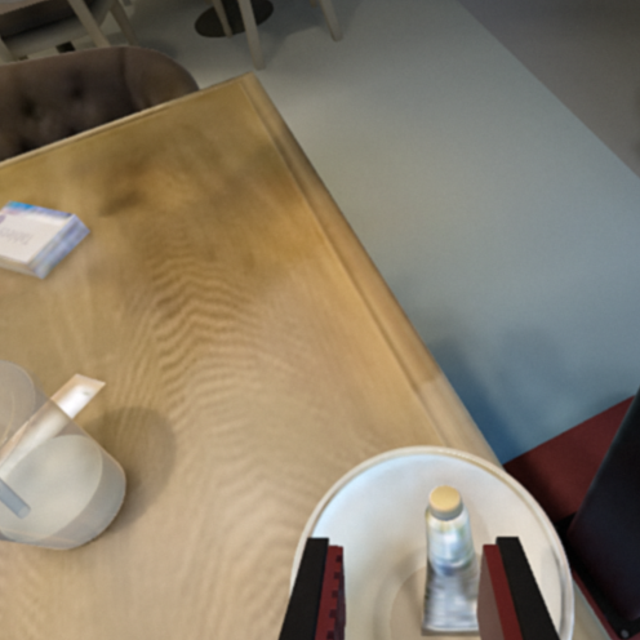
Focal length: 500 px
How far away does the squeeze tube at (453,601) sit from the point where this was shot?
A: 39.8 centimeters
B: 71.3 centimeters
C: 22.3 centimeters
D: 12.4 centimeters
C
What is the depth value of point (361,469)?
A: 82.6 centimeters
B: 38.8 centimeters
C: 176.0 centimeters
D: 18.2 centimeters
D
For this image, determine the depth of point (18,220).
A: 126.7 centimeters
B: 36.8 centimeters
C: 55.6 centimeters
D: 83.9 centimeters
C
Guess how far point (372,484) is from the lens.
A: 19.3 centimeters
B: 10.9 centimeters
A
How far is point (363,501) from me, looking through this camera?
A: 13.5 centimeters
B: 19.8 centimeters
B
